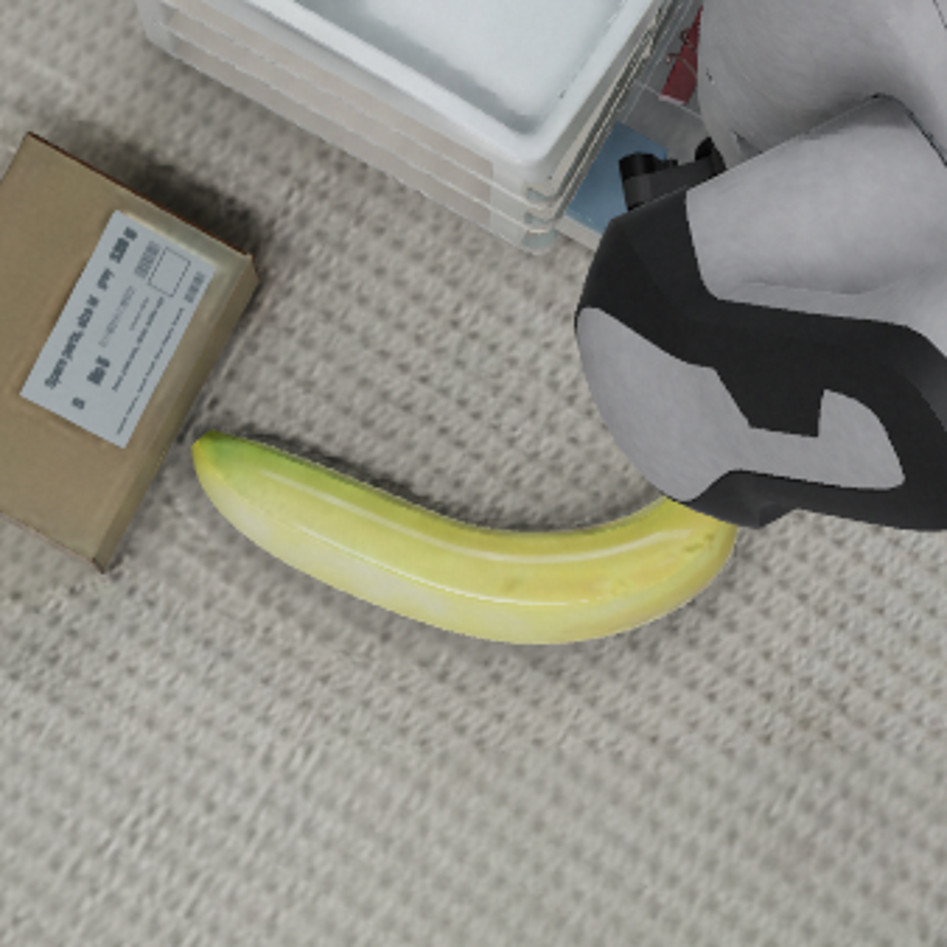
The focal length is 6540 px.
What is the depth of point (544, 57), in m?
2.044
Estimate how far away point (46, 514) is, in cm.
216.2
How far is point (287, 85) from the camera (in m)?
2.168
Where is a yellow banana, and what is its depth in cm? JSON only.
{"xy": [399, 539], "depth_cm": 218.9}
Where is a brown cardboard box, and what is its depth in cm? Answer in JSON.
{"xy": [93, 287], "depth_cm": 216.8}
